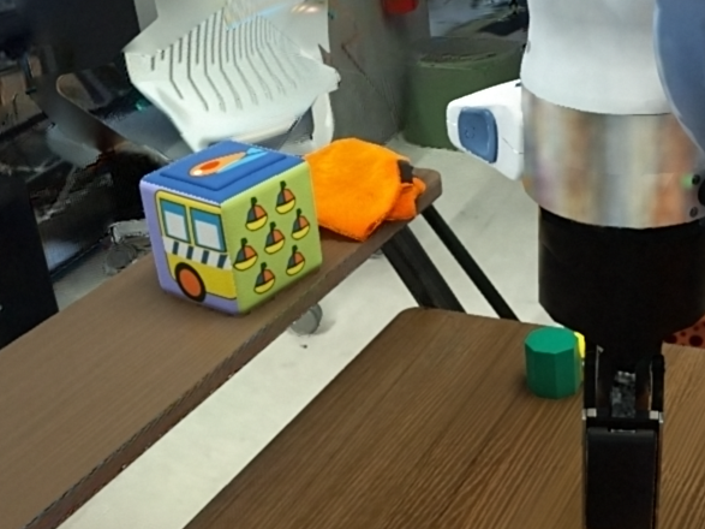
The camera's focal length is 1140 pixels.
Checking: how far is point x=278, y=453 from my camera right now? -> 81.4 centimeters.
Does the orange cloth seen at x=347, y=176 appear deeper in the image than point x=225, y=233? -> Yep.
How far would I have to move to get from point x=229, y=261 to the green octagonal block seen at x=560, y=357 in a straight line? -> 25.6 centimeters.
is the colourful toy cube seen at x=244, y=201 nearer to camera compared to point x=649, y=182 -> Nope.
dist the colourful toy cube seen at x=244, y=201 to point x=649, y=182? -> 33.8 centimeters.
Depth reading at point x=162, y=100? -> 215.0 centimeters.
For this image, determine the depth of the green octagonal block seen at x=560, y=357. -> 81.2 centimeters.
Which object has the greater depth, point x=321, y=328 or point x=314, y=280? -> Point x=321, y=328.
